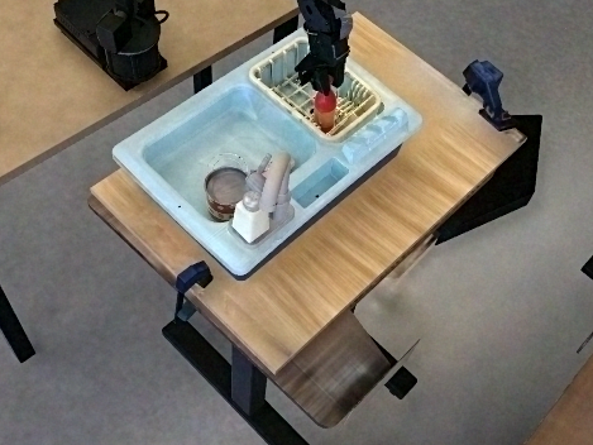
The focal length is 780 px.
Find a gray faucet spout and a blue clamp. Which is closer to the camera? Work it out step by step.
Gray faucet spout: at (282, 161), depth ~ 92.1 cm
Blue clamp: at (486, 75), depth ~ 129.3 cm
Compare the depths: 92.1 < 129.3
Closer to the camera: gray faucet spout
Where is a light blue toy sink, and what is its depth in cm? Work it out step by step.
Pixel: (166, 147)
Edge pixels: (219, 78), (328, 211)
Apparent size = sqrt((328 - 219)**2 + (211 - 78)**2) = 172 px
Real size ~ 26.7 cm
Distance from the camera = focal length * real size / apparent size = 780 * 26.7 / 172 = 121.1 cm
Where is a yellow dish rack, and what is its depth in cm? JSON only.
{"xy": [357, 118], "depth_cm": 117.8}
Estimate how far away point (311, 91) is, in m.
1.273
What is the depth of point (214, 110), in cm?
118.7
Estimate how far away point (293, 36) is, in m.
1.266
